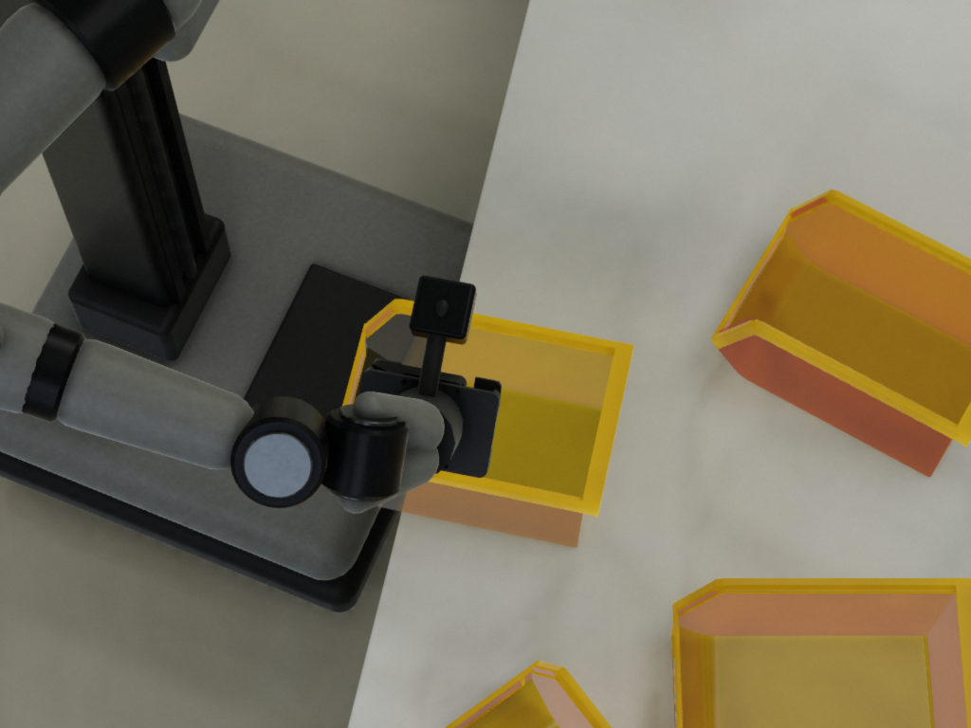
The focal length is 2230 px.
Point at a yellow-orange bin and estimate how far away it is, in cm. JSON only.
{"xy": [839, 312], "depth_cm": 197.8}
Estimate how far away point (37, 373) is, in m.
1.468
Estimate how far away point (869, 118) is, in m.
2.058
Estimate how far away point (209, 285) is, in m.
2.583
